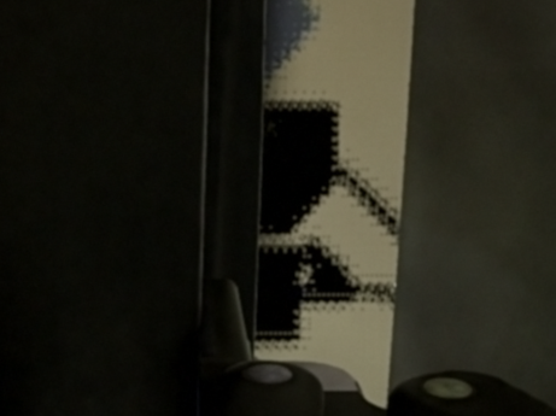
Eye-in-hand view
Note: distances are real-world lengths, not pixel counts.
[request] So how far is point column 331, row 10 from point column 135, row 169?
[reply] Approximately 63 mm.
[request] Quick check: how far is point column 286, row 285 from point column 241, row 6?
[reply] Approximately 49 mm.
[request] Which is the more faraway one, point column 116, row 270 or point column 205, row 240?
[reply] Point column 205, row 240.
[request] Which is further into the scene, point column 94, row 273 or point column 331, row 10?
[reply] Point column 331, row 10.
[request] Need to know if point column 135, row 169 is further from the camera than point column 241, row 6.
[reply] No.
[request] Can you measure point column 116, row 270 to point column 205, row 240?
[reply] Approximately 42 mm.
